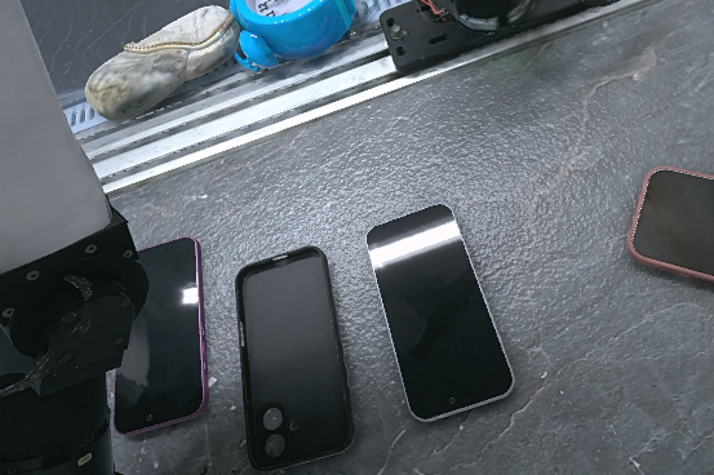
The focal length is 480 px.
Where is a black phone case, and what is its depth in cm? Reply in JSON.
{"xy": [318, 389], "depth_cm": 33.5}
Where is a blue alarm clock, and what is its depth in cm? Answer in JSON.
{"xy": [313, 8], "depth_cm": 41.7}
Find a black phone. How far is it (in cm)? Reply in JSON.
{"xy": [433, 283], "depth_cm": 34.1}
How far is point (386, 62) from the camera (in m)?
0.442
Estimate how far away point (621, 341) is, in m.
0.309
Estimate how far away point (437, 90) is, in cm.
41.7
